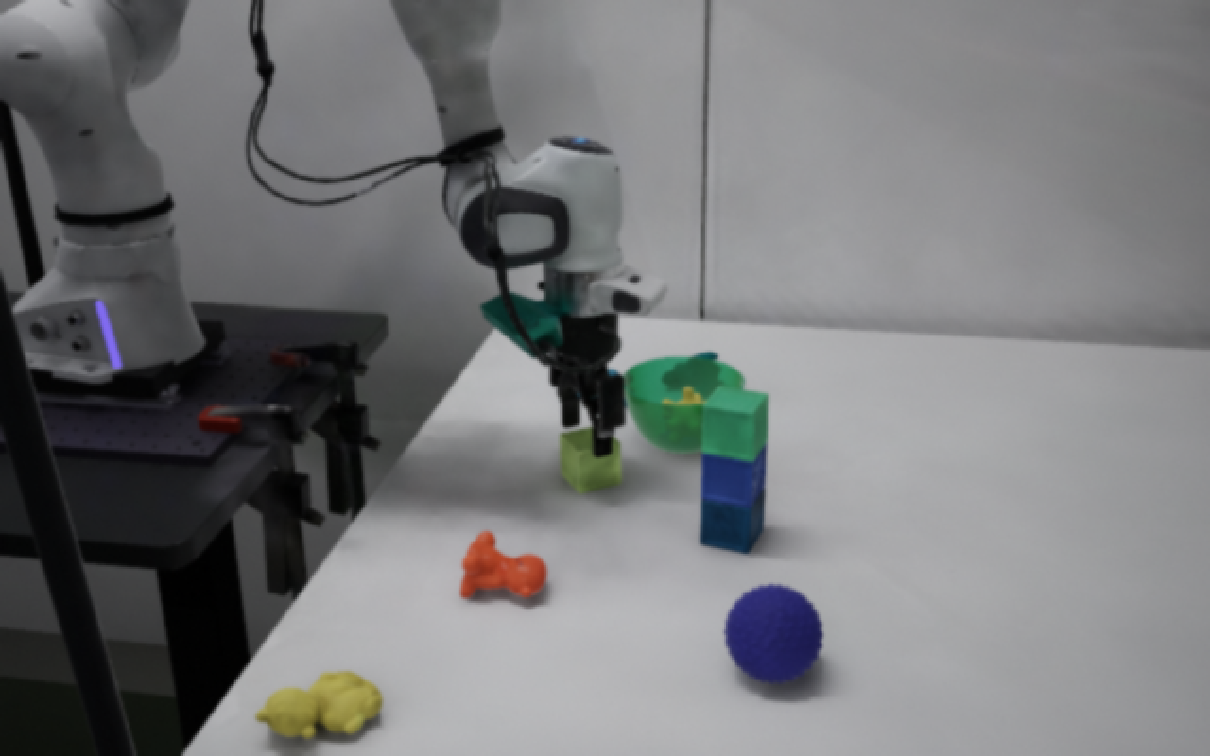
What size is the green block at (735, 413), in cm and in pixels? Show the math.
Actual span ≈ 7.3 cm
Edge pixels: (733, 459), (737, 389)
Span in pixels = √((737 − 733)² + (459 − 389)²) = 70 px
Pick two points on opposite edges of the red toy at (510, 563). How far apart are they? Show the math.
Actual span ≈ 8.1 cm
Edge pixels: (461, 565), (544, 563)
Span in pixels = √((544 − 461)² + (565 − 563)²) = 83 px
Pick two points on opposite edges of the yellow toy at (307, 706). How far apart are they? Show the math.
Actual span ≈ 10.1 cm
Edge pixels: (257, 713), (381, 697)
Span in pixels = √((381 − 257)² + (713 − 697)²) = 125 px
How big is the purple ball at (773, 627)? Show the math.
Actual span ≈ 8.5 cm
Edge pixels: (773, 584), (773, 683)
Span in pixels = 683 − 584 = 99 px
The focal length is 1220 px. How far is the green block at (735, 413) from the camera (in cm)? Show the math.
Distance from the camera = focal length × actual span ÷ span in pixels = 1220 × 7.3 ÷ 70 = 127.2 cm
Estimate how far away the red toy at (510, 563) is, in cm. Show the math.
Distance from the camera = focal length × actual span ÷ span in pixels = 1220 × 8.1 ÷ 83 = 119.1 cm
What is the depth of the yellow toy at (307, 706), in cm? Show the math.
Distance from the camera = focal length × actual span ÷ span in pixels = 1220 × 10.1 ÷ 125 = 98.6 cm
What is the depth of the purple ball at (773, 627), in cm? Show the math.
Distance from the camera = focal length × actual span ÷ span in pixels = 1220 × 8.5 ÷ 99 = 104.7 cm
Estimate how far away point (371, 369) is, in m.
2.07
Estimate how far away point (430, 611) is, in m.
1.19
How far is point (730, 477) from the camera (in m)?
1.25
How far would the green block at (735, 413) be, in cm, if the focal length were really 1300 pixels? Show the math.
Distance from the camera = focal length × actual span ÷ span in pixels = 1300 × 7.3 ÷ 70 = 135.6 cm
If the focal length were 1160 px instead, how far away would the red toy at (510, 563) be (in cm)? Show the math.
Distance from the camera = focal length × actual span ÷ span in pixels = 1160 × 8.1 ÷ 83 = 113.2 cm
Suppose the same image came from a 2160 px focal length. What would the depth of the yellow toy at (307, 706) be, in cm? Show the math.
Distance from the camera = focal length × actual span ÷ span in pixels = 2160 × 10.1 ÷ 125 = 174.5 cm
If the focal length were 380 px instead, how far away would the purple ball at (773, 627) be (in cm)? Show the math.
Distance from the camera = focal length × actual span ÷ span in pixels = 380 × 8.5 ÷ 99 = 32.6 cm
